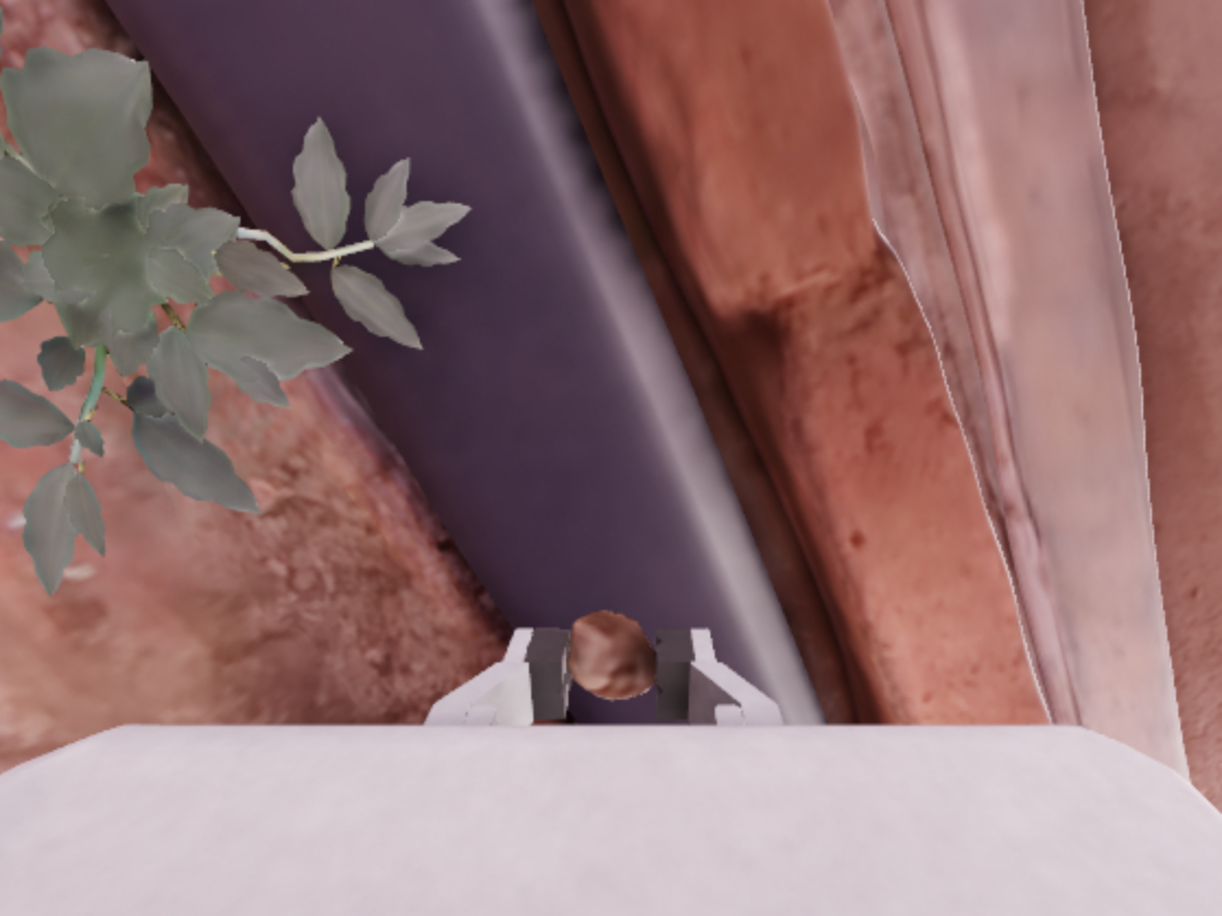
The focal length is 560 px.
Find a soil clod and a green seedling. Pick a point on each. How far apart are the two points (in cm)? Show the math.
Soil clod: at (628, 659), depth ≈ 15.4 cm
Green seedling: at (88, 125), depth ≈ 9.3 cm
Gap across the image ≈ 13.7 cm
Depth gap = 15.4 − 9.3 = 6.1 cm
Distance = √(gap across the image² + depth gap²) = √(13.7² + 6.1²) = 15.0 cm
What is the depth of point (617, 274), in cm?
18.6
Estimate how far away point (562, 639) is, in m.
0.146
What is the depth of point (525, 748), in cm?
9.8
